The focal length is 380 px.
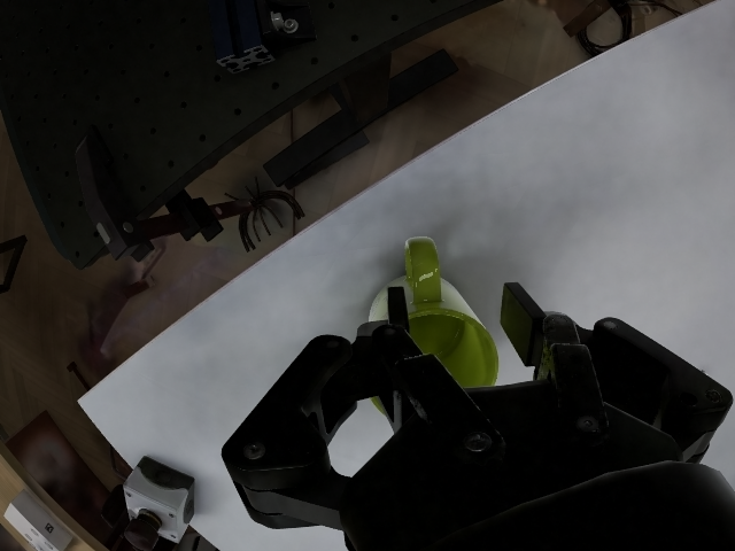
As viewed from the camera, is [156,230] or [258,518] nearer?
[258,518]

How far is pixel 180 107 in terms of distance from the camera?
0.220 metres

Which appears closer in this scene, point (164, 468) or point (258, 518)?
point (258, 518)

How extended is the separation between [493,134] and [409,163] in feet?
0.241

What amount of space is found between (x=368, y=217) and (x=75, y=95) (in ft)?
0.881

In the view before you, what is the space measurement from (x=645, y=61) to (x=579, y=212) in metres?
0.177

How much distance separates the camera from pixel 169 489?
342 millimetres

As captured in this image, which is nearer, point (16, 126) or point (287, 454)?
point (287, 454)

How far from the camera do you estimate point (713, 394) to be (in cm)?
6.9

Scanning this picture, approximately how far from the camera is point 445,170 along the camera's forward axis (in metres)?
0.287

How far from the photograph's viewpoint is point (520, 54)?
88.3cm

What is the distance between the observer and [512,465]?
0.069 metres

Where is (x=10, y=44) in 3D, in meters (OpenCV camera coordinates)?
(-0.347, -0.225, 0.197)

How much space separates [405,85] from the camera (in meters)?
0.840

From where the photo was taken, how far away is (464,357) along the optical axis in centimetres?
28.6

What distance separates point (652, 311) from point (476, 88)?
818 mm

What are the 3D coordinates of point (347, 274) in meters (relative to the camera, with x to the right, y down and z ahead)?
(-0.017, 0.000, 0.310)

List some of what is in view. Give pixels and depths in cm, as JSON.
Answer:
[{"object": "white box", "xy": [46, 530], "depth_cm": 48.1}, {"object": "emergency stop button box", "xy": [157, 487], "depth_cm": 33.8}]
